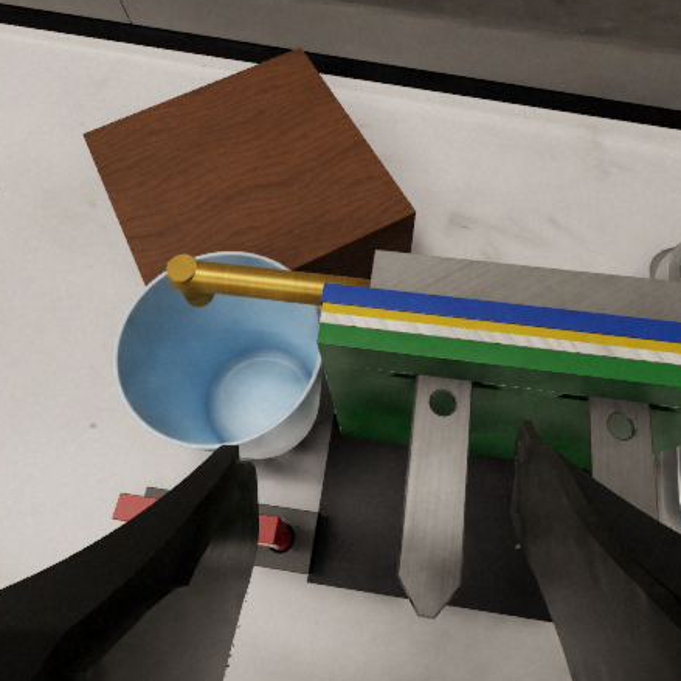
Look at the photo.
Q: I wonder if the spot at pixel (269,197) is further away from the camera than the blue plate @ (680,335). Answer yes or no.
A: yes
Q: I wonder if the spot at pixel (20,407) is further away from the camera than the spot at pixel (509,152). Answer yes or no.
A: no
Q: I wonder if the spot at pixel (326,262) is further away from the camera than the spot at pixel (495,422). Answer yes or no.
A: yes
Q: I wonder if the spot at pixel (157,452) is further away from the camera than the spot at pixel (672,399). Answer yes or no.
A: yes
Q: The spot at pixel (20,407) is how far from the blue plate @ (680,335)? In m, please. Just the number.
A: 0.289
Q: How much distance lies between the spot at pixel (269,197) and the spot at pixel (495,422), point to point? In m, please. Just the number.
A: 0.153
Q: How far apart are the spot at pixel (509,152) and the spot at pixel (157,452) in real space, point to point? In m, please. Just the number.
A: 0.264
